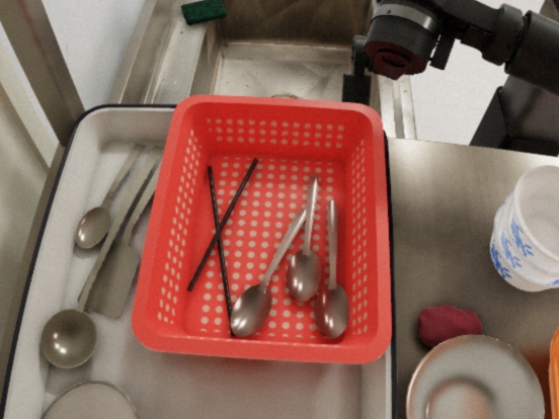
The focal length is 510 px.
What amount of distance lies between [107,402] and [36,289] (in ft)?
0.472

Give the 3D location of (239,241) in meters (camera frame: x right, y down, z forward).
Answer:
(-0.042, 0.034, 0.542)

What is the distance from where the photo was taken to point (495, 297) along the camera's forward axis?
1.709 feet

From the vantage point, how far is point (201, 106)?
1.835ft

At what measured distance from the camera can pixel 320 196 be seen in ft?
1.875

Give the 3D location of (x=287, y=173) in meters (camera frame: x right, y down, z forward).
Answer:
(0.009, -0.041, 0.587)

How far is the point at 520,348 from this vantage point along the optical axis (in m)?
0.490

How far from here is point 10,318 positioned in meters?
0.502

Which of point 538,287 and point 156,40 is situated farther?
point 156,40

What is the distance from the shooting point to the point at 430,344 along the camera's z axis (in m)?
0.483

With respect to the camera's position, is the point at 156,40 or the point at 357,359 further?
the point at 156,40

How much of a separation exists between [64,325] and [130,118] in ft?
0.839

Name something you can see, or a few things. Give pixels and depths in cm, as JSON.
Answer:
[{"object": "rice bowls", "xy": [555, 199], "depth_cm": 49.4}, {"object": "small ladle", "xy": [96, 217], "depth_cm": 55.7}, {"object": "steel bowl", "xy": [455, 399], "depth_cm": 46.3}, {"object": "soup ladle", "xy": [78, 328], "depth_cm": 48.9}]

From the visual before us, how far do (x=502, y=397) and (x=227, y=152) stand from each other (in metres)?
0.407

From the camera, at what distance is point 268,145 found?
1.938ft

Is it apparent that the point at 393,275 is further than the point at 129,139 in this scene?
No

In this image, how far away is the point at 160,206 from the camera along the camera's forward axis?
48.8 cm

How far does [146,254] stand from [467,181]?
0.384 meters
